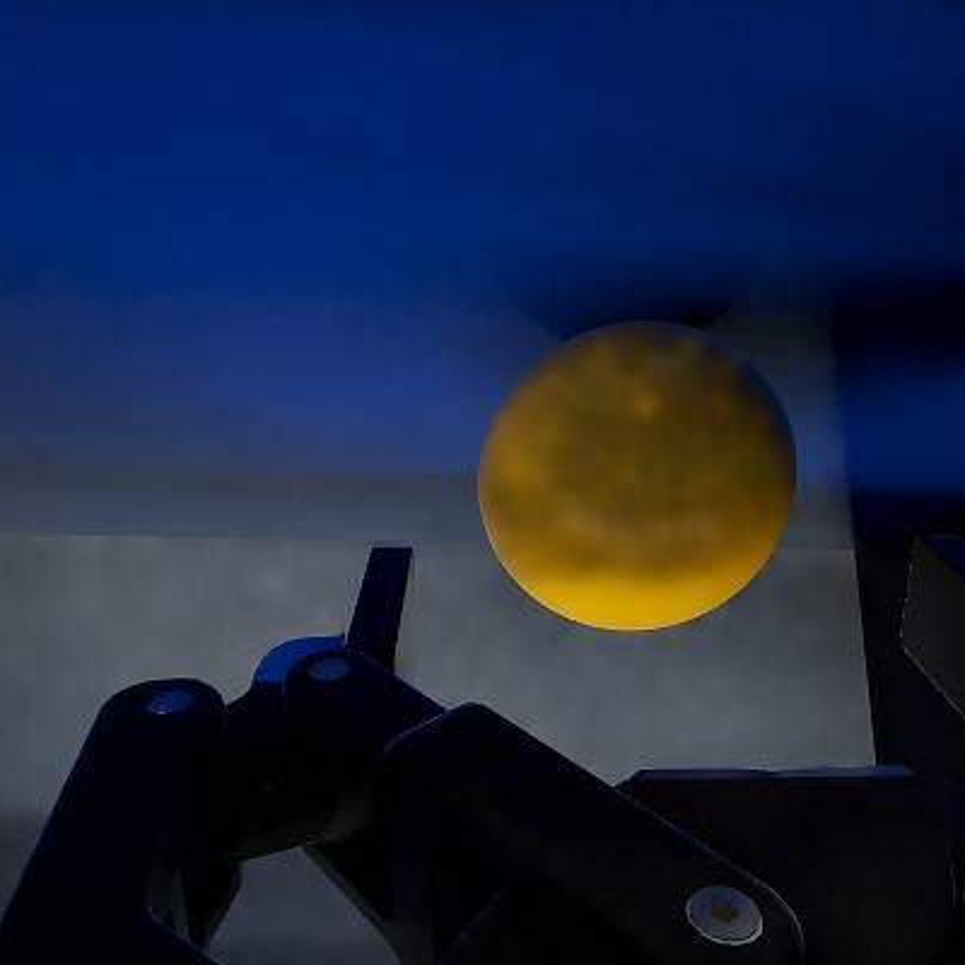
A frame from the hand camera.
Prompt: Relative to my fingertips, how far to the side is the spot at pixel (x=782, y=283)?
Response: My estimate is 0.9 inches right.

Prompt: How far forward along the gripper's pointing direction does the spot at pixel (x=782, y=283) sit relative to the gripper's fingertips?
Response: About 0.4 inches along the axis.

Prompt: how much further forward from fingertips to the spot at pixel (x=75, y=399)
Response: Around 2.5 inches to go.

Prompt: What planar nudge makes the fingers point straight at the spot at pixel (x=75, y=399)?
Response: You'd go 5.2 inches left and 0.6 inches up.

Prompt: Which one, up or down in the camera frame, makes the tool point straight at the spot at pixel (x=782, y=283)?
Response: Move up in the image.

